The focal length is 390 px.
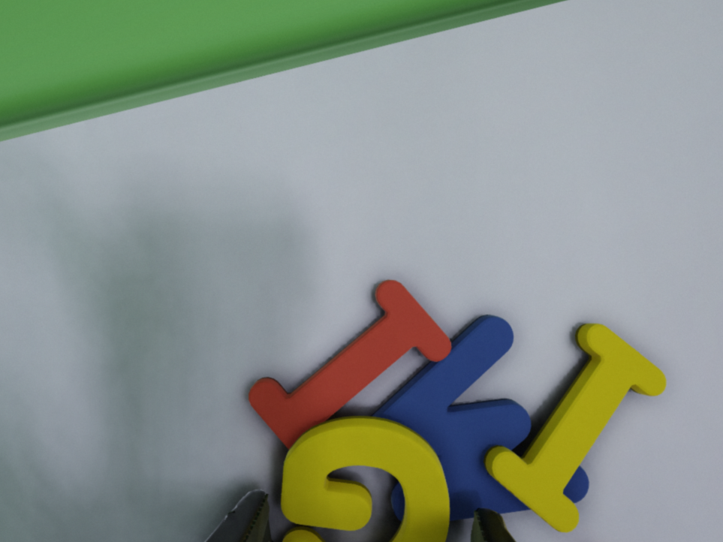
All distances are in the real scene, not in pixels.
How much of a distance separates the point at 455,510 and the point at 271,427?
0.046 meters

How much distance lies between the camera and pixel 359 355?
89mm

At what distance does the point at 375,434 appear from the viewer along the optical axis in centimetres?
8.1

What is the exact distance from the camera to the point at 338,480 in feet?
0.287

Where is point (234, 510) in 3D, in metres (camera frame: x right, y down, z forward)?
(-0.026, 0.048, 0.079)

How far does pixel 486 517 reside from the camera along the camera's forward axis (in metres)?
0.080

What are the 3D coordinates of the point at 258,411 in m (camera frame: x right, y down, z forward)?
(-0.023, 0.032, 0.087)

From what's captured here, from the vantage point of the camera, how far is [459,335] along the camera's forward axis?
3.70 inches

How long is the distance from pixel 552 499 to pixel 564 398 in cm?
2.2

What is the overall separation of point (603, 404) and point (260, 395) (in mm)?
78

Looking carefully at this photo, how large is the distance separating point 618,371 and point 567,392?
0.040 feet

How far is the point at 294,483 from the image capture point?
0.274ft

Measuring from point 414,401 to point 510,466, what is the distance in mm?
24

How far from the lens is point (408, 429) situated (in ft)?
0.276

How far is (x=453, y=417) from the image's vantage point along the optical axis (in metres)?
0.090

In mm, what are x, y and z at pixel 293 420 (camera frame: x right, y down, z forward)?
(-15, 34, 88)

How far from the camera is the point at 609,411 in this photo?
0.090 meters
